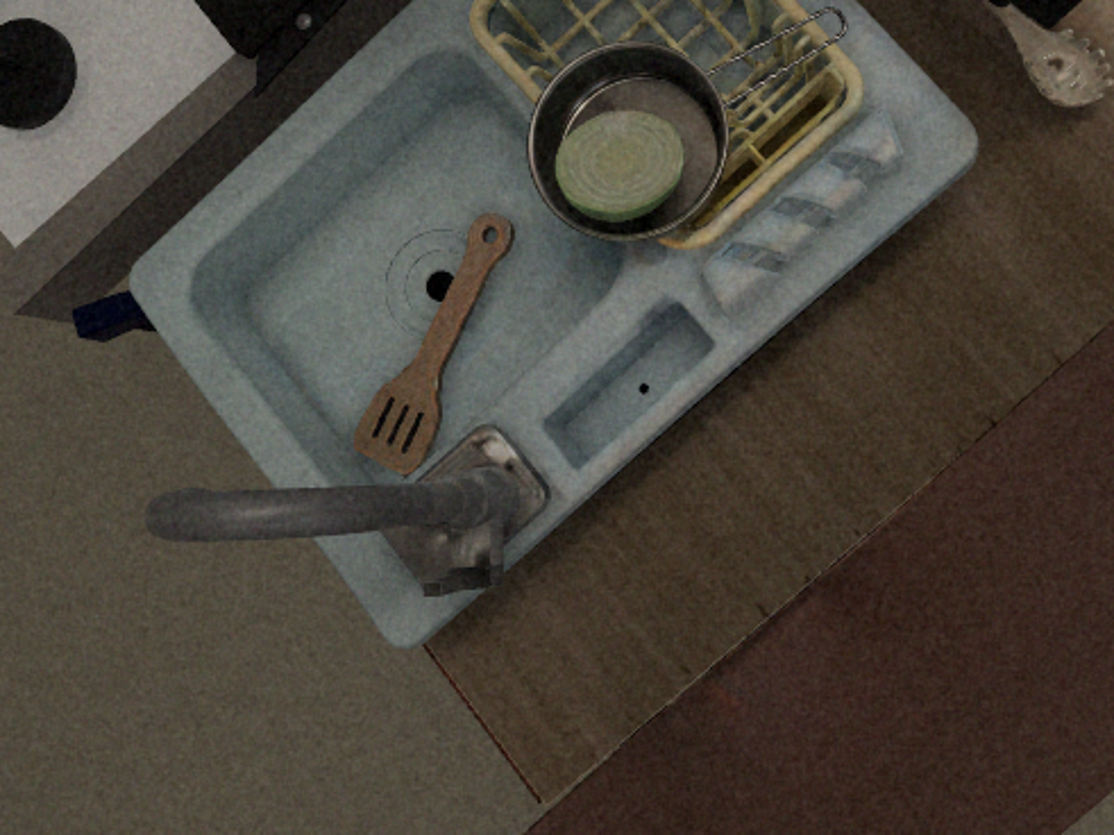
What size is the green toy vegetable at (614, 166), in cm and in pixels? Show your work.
Actual size ≈ 6.0 cm
Edges: (555, 166), (682, 166)
Size in pixels = 682 - 555 = 127 px
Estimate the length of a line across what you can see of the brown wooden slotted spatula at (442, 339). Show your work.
Actual size ≈ 15.6 cm
Edges: (381, 463), (504, 217)
Size in pixels = √((504 - 381)² + (463 - 217)²) = 275 px
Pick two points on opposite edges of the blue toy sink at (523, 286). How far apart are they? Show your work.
Actual size ≈ 26.7 cm
Edges: (331, 79), (661, 435)
Size in pixels = √((661 - 331)² + (435 - 79)²) = 485 px
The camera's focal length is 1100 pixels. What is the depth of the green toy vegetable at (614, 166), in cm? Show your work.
Distance = focal length · actual size / size in pixels = 1100 · 6.0 / 127 = 52.0 cm
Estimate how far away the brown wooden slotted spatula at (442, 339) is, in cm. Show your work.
Distance = focal length · actual size / size in pixels = 1100 · 15.6 / 275 = 62.4 cm
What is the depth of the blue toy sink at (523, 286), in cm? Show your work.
Distance = focal length · actual size / size in pixels = 1100 · 26.7 / 485 = 60.6 cm
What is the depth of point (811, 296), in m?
0.55
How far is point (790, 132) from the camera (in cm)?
58.8
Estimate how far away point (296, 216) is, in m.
0.63
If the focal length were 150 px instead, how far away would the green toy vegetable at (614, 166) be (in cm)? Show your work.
Distance = focal length · actual size / size in pixels = 150 · 6.0 / 127 = 7.1 cm
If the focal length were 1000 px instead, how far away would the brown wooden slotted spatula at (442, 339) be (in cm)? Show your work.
Distance = focal length · actual size / size in pixels = 1000 · 15.6 / 275 = 56.7 cm
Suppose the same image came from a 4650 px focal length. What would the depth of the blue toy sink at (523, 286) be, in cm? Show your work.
Distance = focal length · actual size / size in pixels = 4650 · 26.7 / 485 = 256.0 cm
